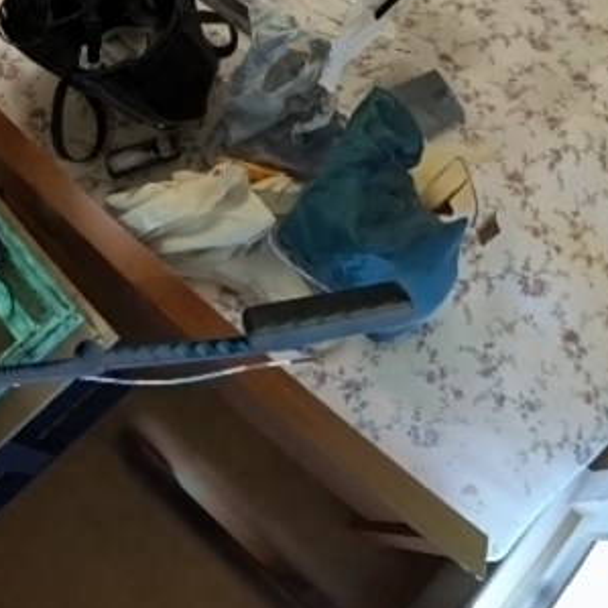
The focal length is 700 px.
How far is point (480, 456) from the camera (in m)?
1.179
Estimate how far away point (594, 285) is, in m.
1.336
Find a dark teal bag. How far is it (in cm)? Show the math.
Pixel: (403, 236)
Edge pixels: (322, 168), (457, 275)
Apparent size = sqrt((457 - 322)^2 + (275 - 168)^2) = 172 px
True size: about 26.4 cm
Distance = focal length * true size / apparent size = 700 * 26.4 / 172 = 107.4 cm
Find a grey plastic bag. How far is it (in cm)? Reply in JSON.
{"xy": [275, 94], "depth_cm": 115.7}
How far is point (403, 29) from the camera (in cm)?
153.4
